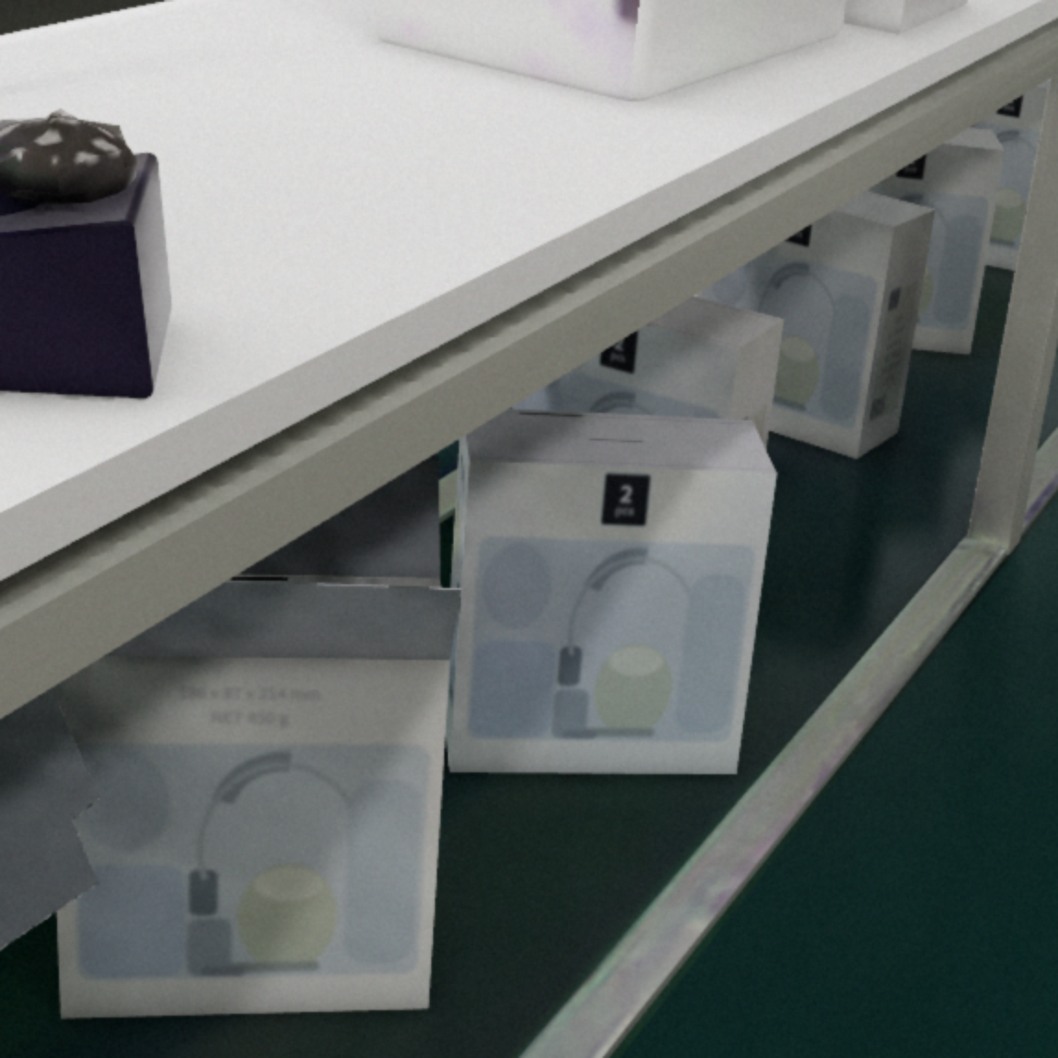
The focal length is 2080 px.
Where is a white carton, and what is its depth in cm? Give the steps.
Position in the image: (577, 540)
Edge pixels: (601, 773), (618, 414)
Size in pixels = √((618 - 601)² + (773 - 414)²) = 359 px
Actual size ≈ 23.2 cm
Depth = focal length · actual size / size in pixels = 2080 · 23.2 / 359 = 134.4 cm
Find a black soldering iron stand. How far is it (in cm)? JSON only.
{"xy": [94, 292], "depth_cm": 61.4}
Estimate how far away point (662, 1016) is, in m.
1.130
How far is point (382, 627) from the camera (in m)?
0.979
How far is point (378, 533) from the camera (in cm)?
108.1
